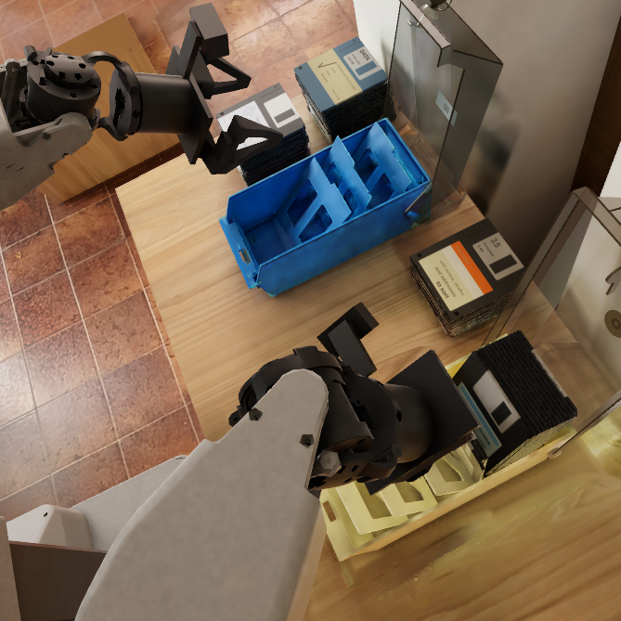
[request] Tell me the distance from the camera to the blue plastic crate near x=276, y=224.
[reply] 756mm
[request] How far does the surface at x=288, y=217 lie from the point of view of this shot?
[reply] 738mm
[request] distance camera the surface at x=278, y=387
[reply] 301mm
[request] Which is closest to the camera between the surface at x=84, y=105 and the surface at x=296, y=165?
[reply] the surface at x=84, y=105
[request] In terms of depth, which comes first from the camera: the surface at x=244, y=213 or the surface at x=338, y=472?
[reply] the surface at x=338, y=472
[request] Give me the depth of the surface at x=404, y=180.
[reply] 664mm
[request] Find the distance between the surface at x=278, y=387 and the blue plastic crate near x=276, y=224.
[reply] 481mm
